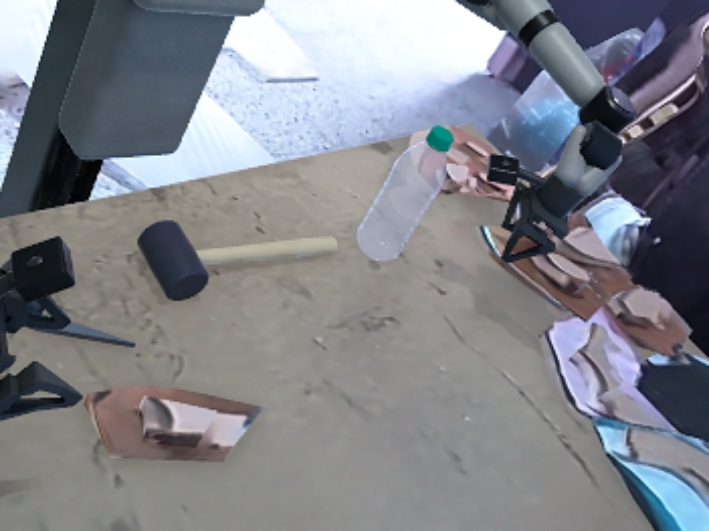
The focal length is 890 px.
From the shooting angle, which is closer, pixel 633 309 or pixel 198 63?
pixel 198 63

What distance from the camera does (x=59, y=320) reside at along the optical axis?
2.812 ft

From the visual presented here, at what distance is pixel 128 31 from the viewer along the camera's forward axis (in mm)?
1161

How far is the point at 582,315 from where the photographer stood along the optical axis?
1262mm

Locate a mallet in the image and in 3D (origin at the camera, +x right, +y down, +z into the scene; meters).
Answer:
(172,253), at (-0.215, -0.015, 1.079)

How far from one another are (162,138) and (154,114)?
5.7cm

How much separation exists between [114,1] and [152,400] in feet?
1.760

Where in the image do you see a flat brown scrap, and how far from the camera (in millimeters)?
[592,291], 1318 millimeters

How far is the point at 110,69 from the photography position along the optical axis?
47.24 inches

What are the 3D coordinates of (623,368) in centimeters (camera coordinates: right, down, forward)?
(43.4, 16.6, 141.2)

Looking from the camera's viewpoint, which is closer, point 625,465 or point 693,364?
point 625,465

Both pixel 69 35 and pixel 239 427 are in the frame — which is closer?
pixel 239 427

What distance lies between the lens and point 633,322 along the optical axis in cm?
149.6

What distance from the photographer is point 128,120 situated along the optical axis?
1.279 metres

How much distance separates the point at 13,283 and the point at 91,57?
57.7 cm

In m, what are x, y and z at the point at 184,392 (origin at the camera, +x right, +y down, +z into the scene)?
(-0.183, 0.138, 0.991)

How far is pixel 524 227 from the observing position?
1.208 m

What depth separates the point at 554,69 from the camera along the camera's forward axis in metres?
1.241

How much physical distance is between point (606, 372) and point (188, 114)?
74.5 centimetres
